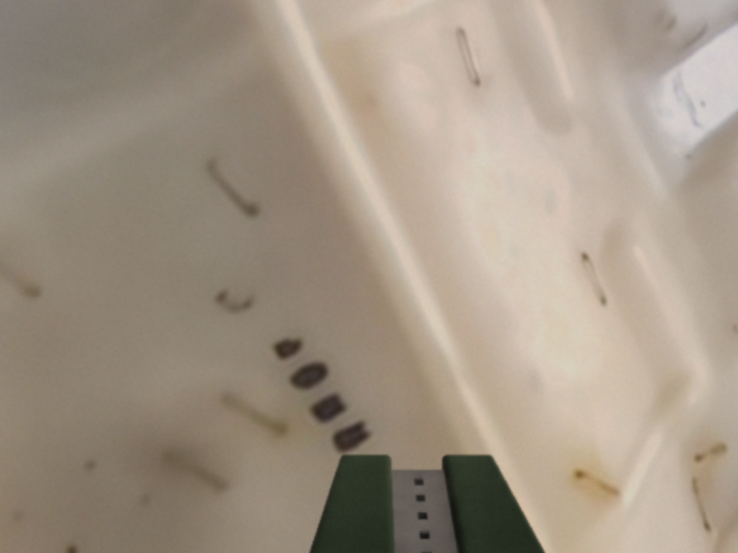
The camera sees the point at <417, 248> at a depth of six inches.
The point at <383, 349> has a depth from the camera of six inches.
The point at <540, 346> lies at roughly seven inches from the camera.
Along the camera's viewing axis, the point at <203, 539> is six inches out.
The point at <540, 346> and the point at <383, 349> sit about one inch from each other.
The distance between the lens and the point at <534, 282> is seven inches.
